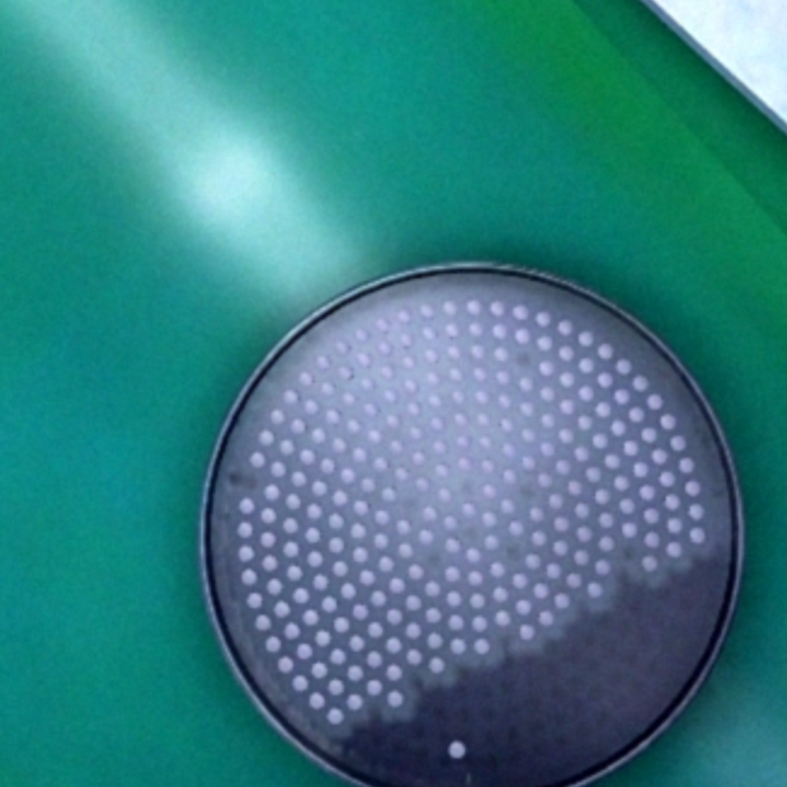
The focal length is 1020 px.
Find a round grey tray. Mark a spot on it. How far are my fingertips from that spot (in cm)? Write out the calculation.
Where the fingertips would meet: at (445, 768), depth: about 18.1 cm
Round grey tray: at (354, 572), depth: about 18.9 cm
Ahead = object depth - fingertip depth = 18.9 - 18.1 = 0.8 cm
Right of the fingertips: about -1.7 cm
Down from the fingertips: about -3.3 cm
Total distance = sqrt(ahead^2 + right^2 + down^2) = sqrt(0.8^2 + (-1.7)^2 + (-3.3)^2) = 3.8 cm
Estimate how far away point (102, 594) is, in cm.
19.4
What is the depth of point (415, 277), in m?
0.190
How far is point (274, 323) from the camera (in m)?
0.196
